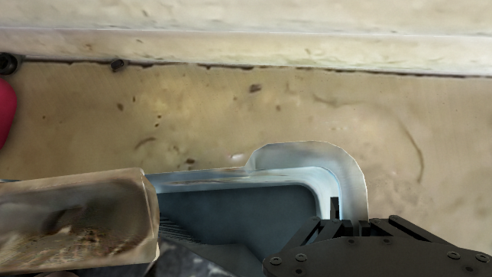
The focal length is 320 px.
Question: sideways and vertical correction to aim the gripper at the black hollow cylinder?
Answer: left by 13.3 inches; up by 2.8 inches

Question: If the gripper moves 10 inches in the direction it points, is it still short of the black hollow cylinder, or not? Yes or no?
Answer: no

